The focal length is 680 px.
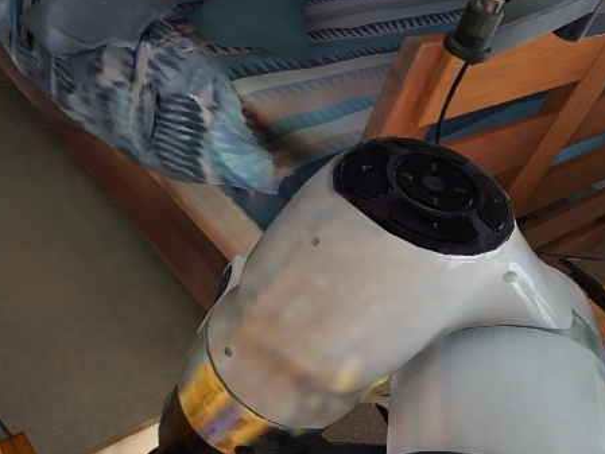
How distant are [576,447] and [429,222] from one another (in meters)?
0.10

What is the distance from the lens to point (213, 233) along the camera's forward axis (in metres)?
1.59

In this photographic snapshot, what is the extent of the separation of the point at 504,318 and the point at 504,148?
1.15m

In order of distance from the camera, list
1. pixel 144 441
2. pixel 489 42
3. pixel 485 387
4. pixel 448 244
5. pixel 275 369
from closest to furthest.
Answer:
1. pixel 448 244
2. pixel 485 387
3. pixel 275 369
4. pixel 489 42
5. pixel 144 441

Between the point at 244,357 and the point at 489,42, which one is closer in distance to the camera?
the point at 244,357

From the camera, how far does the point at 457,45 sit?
46.0 cm

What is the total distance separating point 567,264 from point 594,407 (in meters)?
0.68

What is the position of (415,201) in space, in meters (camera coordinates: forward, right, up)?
(0.264, 0.041, 0.009)

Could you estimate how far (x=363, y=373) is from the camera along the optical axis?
0.29m

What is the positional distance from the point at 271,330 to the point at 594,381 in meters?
0.13

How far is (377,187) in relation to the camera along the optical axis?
10.39 inches

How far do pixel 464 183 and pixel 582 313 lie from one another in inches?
3.71

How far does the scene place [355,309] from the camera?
26.7 cm

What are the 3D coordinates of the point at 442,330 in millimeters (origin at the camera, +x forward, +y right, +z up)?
(297, 58, -45)

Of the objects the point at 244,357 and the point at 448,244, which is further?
the point at 244,357

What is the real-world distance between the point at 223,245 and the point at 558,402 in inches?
52.54

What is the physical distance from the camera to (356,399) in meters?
0.34

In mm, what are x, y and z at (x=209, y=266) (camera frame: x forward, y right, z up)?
(1707, -239, -101)

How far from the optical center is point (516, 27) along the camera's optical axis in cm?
48.8

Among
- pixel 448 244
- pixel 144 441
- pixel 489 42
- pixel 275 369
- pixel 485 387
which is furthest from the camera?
pixel 144 441

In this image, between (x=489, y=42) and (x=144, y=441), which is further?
(x=144, y=441)

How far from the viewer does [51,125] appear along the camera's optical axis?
85.64 inches

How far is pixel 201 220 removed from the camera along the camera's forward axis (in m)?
1.61
